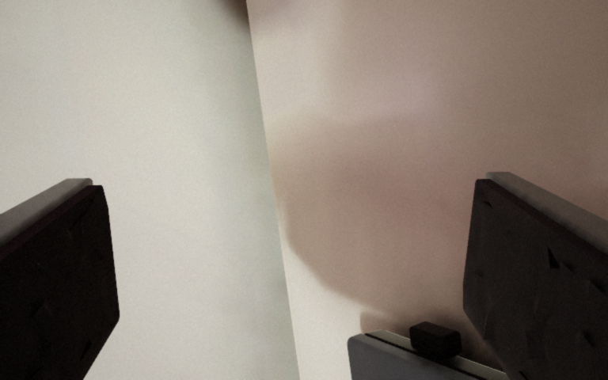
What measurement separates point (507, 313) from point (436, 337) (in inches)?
3.43

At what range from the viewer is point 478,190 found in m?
0.08

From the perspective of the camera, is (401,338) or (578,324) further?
(401,338)

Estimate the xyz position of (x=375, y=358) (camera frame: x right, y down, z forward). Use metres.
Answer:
(0.024, 0.057, 0.162)

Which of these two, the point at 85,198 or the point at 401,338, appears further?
the point at 401,338

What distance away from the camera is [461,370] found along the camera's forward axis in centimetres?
13.9

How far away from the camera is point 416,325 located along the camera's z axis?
0.16 metres

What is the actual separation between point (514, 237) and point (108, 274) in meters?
0.06

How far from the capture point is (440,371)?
139 millimetres

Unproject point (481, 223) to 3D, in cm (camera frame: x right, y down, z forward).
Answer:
(2.8, 0.5, 7.5)

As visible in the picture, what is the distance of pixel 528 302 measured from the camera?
0.06m

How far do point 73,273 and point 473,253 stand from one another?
0.06 metres

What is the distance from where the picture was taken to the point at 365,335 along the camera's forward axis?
17.4 cm

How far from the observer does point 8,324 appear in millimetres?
49

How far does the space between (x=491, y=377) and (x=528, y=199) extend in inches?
3.45

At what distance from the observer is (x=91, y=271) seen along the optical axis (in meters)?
0.07

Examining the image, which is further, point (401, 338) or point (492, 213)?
point (401, 338)
